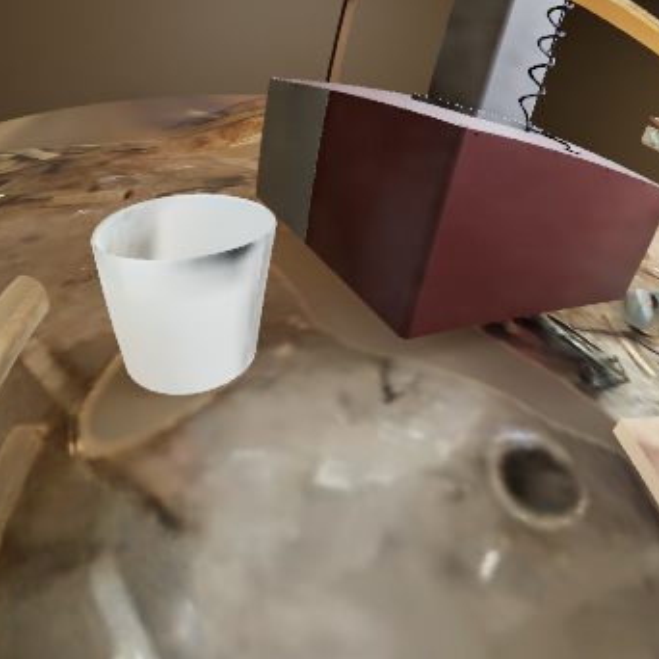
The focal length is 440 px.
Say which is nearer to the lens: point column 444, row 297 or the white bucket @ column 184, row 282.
The nearer one is the white bucket @ column 184, row 282.

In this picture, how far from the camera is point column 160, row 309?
Roughly 0.398 m from the viewpoint.

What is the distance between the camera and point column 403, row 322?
0.507 m or so.

